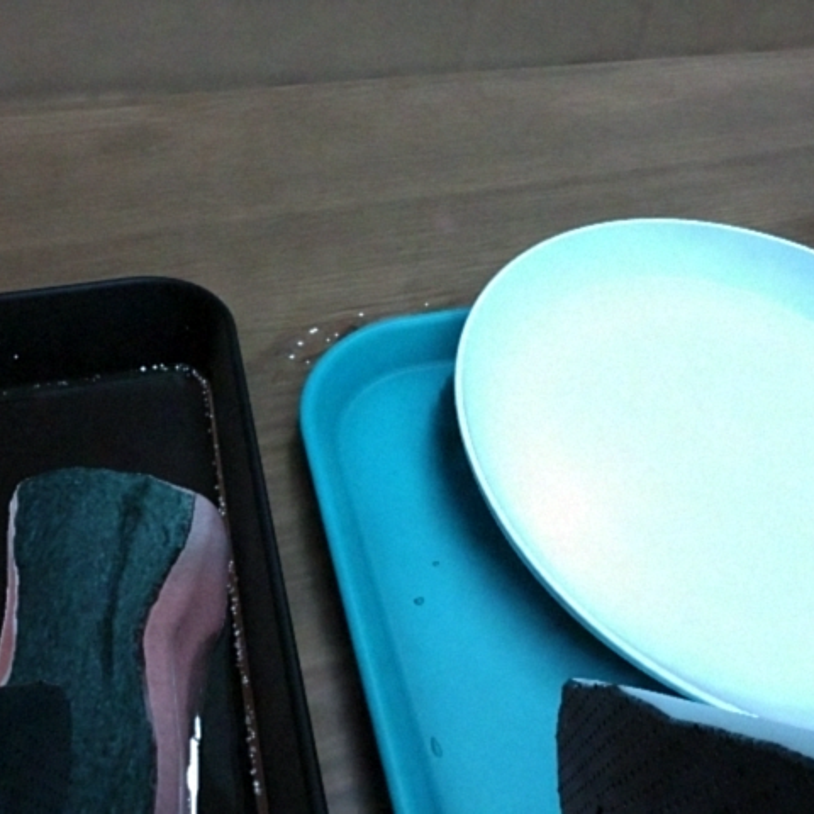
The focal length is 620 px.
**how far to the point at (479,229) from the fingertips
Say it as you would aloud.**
Twenty-eight centimetres

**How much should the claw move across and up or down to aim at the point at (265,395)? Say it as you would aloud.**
Left: three centimetres, up: three centimetres

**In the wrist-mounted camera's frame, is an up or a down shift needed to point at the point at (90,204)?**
Up

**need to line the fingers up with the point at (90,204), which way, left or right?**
Left

